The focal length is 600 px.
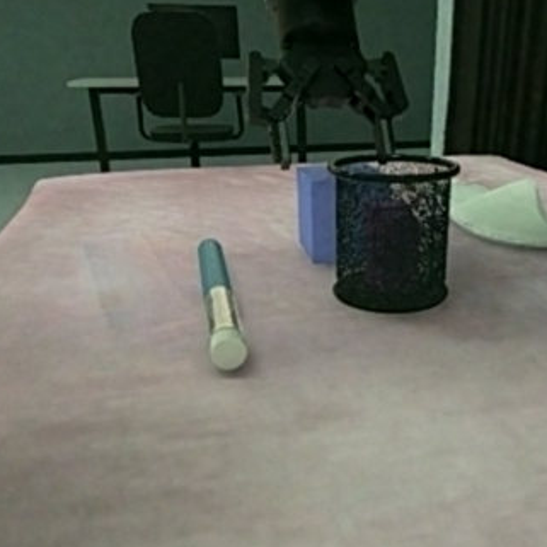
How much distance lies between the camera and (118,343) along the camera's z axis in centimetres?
38.3

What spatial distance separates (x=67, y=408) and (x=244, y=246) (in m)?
0.28

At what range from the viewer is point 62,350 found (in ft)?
1.24

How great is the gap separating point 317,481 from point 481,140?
3.281 feet

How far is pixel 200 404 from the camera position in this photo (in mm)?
309

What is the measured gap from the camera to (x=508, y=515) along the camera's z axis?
216mm

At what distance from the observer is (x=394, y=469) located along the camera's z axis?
247mm

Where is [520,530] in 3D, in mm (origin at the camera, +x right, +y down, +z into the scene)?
(92, 96, 208)

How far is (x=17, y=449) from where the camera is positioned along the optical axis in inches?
11.23

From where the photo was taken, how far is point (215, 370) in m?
0.34

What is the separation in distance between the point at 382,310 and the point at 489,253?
0.17 m

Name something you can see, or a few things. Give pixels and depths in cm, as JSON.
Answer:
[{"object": "long cylinder", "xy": [222, 293], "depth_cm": 39.7}, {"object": "white slipper", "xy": [486, 213], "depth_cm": 57.8}, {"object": "black pen holder", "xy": [423, 300], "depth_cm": 40.1}]

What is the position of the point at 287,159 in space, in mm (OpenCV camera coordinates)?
(17, -98, 527)

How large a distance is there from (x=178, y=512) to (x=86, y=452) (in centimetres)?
6.3

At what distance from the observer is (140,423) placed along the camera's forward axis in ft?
0.97
